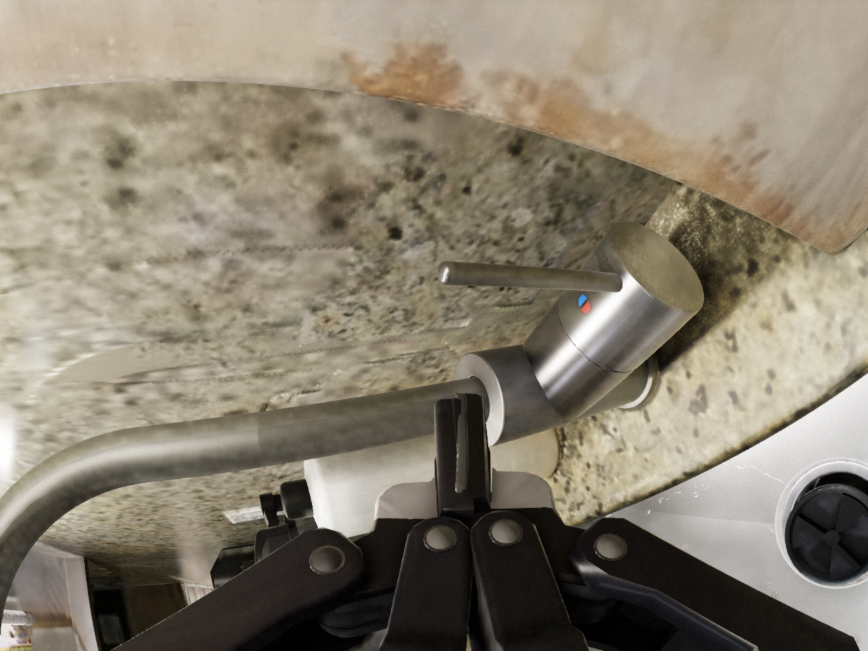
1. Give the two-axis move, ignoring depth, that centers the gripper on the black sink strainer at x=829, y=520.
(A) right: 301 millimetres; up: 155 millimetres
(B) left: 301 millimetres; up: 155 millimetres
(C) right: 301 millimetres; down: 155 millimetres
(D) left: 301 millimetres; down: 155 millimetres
C
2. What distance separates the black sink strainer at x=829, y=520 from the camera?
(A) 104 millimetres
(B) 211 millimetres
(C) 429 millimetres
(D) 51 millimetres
B
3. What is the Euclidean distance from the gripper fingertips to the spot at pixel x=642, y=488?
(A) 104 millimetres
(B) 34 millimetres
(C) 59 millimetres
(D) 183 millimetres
D
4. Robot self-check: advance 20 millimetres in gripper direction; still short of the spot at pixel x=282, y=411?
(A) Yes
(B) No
A
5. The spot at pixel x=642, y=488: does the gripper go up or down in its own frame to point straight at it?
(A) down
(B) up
A
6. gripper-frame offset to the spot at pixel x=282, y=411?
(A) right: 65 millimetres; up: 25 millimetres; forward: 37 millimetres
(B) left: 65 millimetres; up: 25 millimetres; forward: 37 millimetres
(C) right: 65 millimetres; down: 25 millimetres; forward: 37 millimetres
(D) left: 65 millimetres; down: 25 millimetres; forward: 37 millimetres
D
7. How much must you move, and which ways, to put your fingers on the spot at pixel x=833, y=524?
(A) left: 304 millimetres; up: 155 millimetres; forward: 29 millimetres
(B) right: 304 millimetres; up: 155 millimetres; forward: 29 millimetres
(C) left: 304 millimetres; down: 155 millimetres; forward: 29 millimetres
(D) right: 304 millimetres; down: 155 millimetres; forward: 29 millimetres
D
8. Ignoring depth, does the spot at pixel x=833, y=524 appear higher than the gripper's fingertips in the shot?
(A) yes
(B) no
B
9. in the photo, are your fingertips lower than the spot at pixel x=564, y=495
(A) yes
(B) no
B
